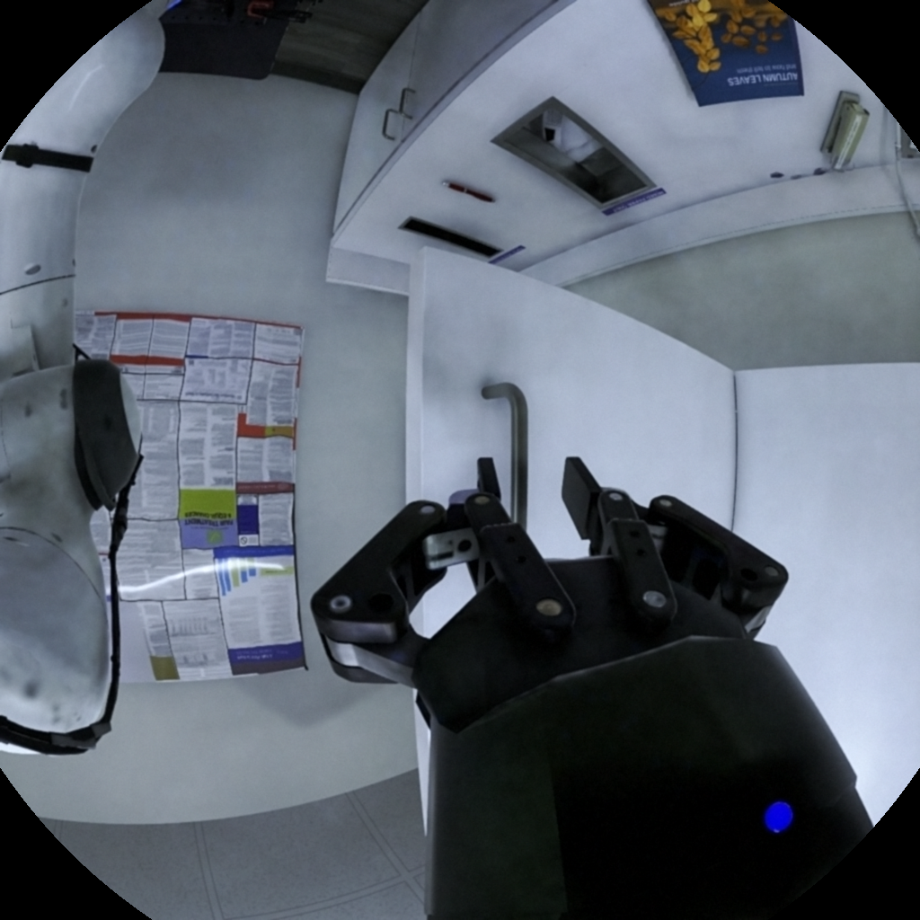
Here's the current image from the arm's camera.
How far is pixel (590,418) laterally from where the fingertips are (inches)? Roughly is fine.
right 2

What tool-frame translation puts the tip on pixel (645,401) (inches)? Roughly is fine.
right 5, up 0 and forward 4

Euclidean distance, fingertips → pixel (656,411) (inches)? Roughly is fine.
7

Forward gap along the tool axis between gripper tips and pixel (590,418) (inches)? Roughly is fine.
3

